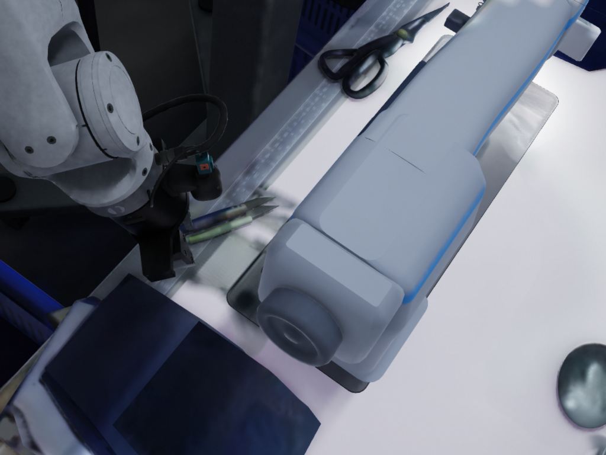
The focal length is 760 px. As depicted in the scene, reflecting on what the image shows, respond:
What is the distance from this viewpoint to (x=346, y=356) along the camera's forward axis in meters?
0.674

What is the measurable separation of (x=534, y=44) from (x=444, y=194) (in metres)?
0.217

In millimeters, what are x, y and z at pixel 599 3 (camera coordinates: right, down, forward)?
(436, -329, 1125)

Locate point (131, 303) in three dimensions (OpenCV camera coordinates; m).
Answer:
(-0.180, 0.080, 0.801)

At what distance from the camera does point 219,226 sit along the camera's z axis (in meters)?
0.867

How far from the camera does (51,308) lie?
939 mm

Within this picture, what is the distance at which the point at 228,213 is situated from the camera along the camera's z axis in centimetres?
87.5

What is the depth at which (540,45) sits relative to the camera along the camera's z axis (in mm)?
777

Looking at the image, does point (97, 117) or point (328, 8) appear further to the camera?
point (328, 8)

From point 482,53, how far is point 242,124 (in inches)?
26.32

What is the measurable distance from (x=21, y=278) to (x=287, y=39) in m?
0.577

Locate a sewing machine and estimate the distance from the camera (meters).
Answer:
(405, 170), 0.672 meters

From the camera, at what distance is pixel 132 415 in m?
0.745

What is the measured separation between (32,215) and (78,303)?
798 millimetres

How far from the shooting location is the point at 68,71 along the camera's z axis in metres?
0.536

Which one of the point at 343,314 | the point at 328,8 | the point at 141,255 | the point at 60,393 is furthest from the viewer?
the point at 328,8

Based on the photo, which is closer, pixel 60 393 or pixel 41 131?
pixel 41 131

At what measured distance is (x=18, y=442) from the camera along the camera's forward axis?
0.731 metres
